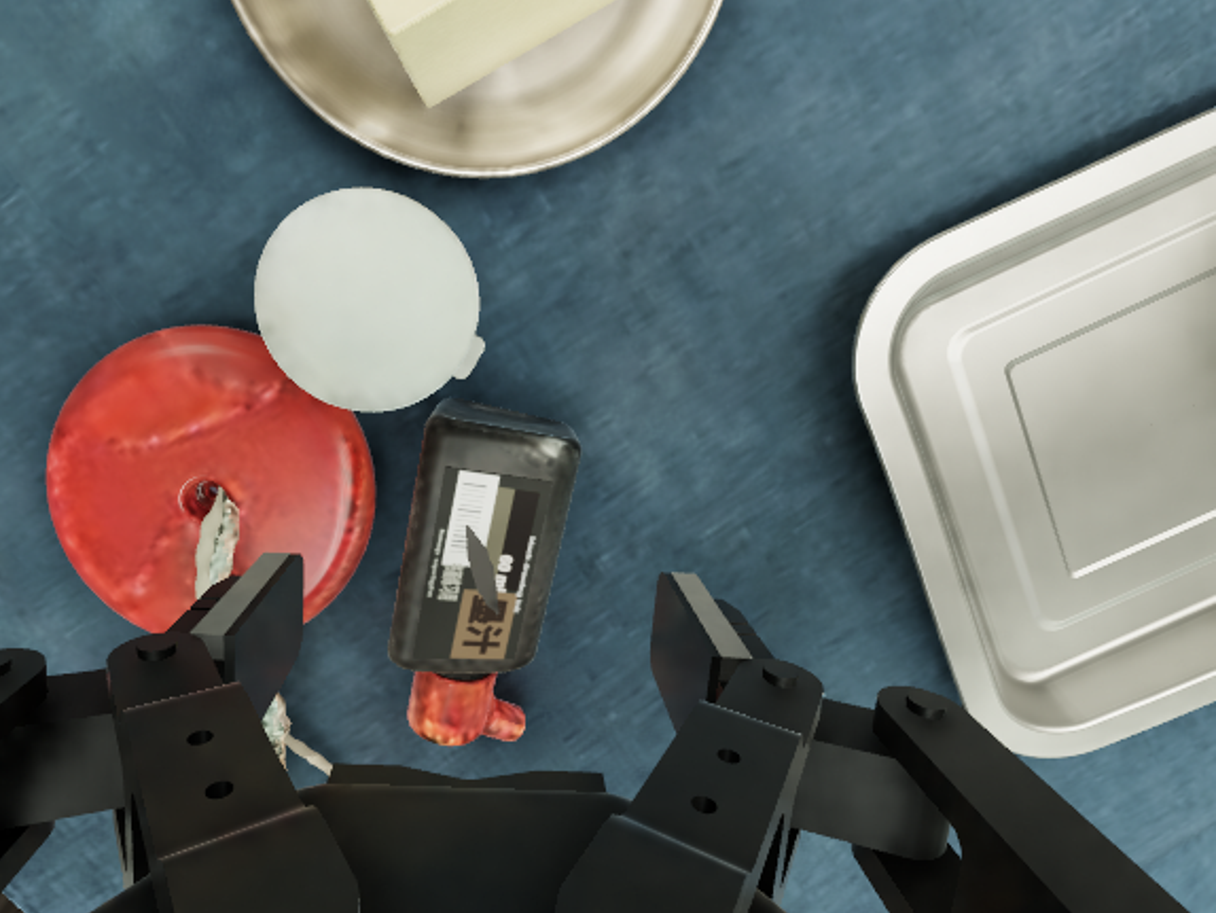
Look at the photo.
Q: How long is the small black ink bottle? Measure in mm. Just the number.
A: 81
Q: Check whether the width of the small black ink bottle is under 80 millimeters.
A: Yes.
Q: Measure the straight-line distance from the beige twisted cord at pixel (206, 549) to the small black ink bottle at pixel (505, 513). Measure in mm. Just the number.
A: 84
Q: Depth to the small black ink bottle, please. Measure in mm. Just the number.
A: 200
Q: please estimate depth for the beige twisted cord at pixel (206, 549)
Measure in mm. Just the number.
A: 201
